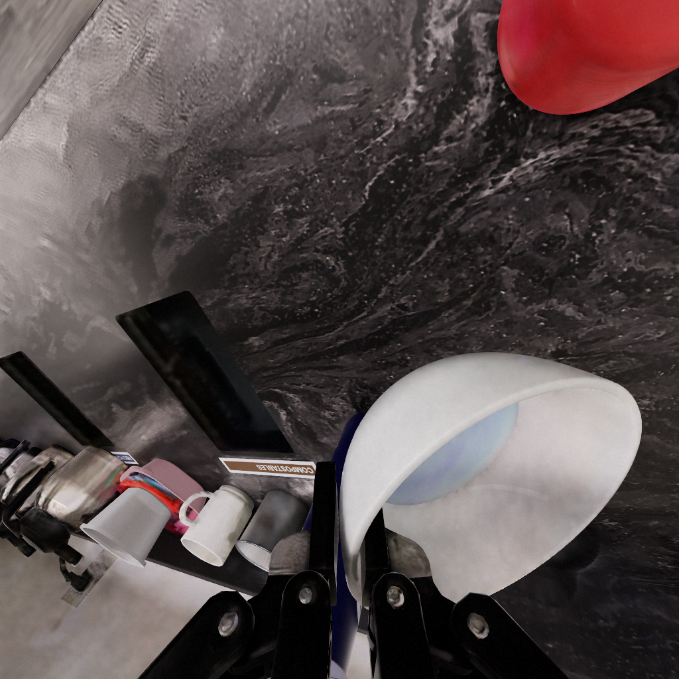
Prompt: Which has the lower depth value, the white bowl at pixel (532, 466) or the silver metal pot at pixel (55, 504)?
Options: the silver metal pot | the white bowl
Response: the white bowl

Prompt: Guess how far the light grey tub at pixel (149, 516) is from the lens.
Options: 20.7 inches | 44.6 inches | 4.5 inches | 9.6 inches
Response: 20.7 inches

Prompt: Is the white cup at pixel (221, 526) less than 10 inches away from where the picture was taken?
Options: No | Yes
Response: No

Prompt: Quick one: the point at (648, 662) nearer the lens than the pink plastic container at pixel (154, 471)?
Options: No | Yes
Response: Yes

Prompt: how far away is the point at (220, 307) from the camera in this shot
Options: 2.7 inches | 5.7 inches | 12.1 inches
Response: 12.1 inches

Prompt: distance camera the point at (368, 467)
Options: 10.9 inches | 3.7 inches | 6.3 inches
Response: 3.7 inches

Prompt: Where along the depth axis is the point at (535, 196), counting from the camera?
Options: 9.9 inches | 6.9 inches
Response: 6.9 inches

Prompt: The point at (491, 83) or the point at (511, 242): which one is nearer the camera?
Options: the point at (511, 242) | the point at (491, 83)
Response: the point at (491, 83)

